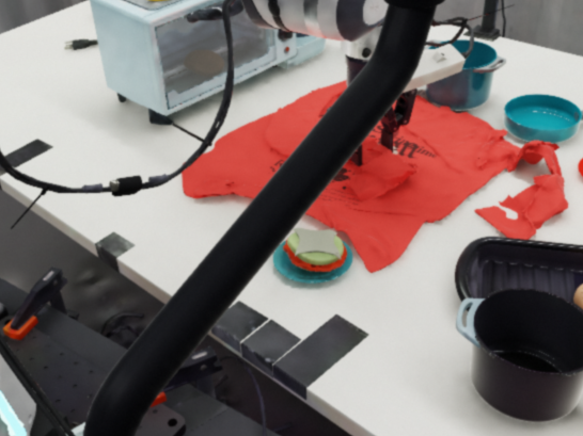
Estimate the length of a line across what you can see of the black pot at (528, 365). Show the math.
Physical size: about 12.7 cm
Edges: (530, 288), (566, 414)
Size in pixels = sqrt((566 - 530)^2 + (414 - 288)^2) = 131 px
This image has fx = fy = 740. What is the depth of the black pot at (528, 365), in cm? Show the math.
Depth = focal length * physical size / size in pixels = 740 * 12.7 / 131 = 71.7 cm
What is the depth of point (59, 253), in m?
2.32
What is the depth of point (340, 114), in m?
0.36
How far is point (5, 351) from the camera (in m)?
0.62
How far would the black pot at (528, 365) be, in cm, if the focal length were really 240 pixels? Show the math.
Depth = focal length * physical size / size in pixels = 240 * 12.7 / 131 = 23.3 cm
